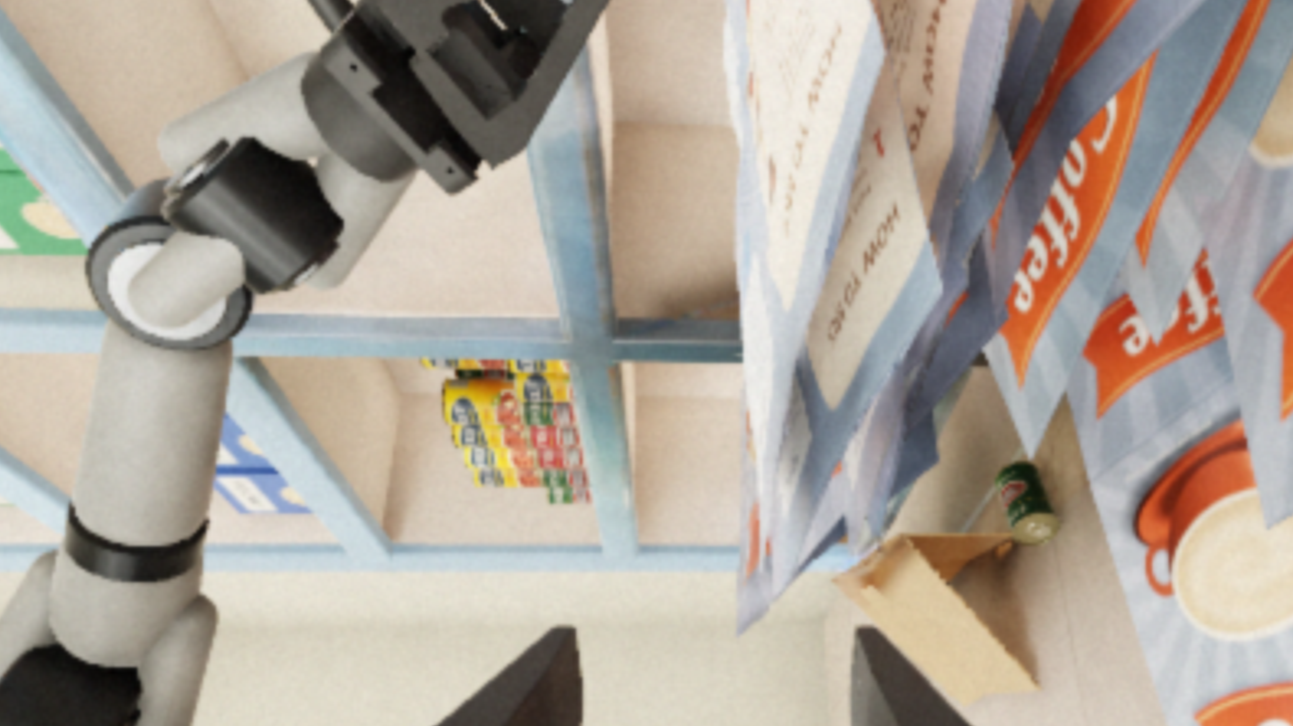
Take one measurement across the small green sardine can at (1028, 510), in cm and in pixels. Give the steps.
Physical span ≈ 9.5 cm
Edge pixels: (1010, 464), (1041, 542)
Span in pixels = √((1041 − 1010)² + (542 − 464)²) = 84 px
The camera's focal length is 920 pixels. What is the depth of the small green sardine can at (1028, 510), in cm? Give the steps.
Distance from the camera = focal length × physical span ÷ span in pixels = 920 × 9.5 ÷ 84 = 104.0 cm
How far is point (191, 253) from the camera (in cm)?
37.7
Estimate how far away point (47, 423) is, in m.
1.154
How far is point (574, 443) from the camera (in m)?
1.077
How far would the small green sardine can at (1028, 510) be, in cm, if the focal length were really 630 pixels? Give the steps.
Distance from the camera = focal length × physical span ÷ span in pixels = 630 × 9.5 ÷ 84 = 71.2 cm
